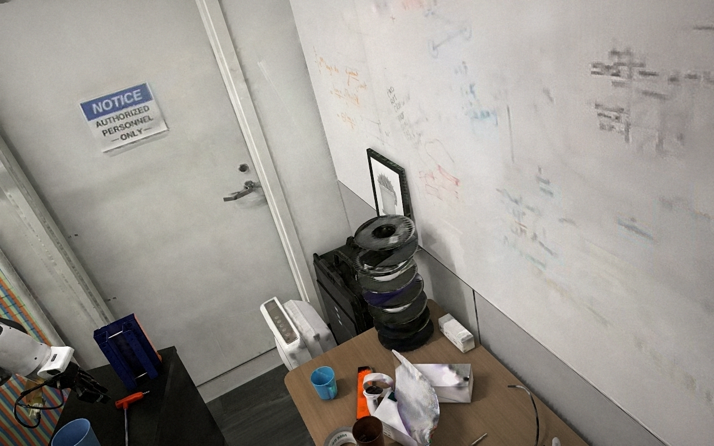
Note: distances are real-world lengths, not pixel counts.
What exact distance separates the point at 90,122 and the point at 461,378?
1737 mm

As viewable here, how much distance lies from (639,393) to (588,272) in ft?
0.94

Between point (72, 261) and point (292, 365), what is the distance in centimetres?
104.1

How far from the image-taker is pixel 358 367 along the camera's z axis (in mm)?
1718

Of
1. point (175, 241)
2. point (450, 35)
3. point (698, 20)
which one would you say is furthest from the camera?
point (175, 241)

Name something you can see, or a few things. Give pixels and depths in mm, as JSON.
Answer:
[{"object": "filament spool", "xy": [393, 300], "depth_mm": 1672}, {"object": "brown cup", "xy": [372, 436], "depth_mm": 1433}, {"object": "blue rack", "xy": [133, 355], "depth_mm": 1572}]

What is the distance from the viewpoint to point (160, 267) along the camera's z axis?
8.083 feet

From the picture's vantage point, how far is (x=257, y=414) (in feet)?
8.51

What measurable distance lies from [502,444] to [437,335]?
45.5 centimetres

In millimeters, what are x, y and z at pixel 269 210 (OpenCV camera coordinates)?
(-443, -63, 2593)

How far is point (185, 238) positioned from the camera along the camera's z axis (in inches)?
96.88

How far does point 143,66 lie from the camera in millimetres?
2095

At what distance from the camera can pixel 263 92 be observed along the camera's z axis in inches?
87.40

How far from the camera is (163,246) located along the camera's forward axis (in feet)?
7.97

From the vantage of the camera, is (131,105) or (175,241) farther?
(175,241)

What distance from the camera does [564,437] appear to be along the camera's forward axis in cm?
136.8

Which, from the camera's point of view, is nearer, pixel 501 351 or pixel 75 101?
pixel 501 351

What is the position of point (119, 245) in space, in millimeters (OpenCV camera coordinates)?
(-1079, 103, 2339)
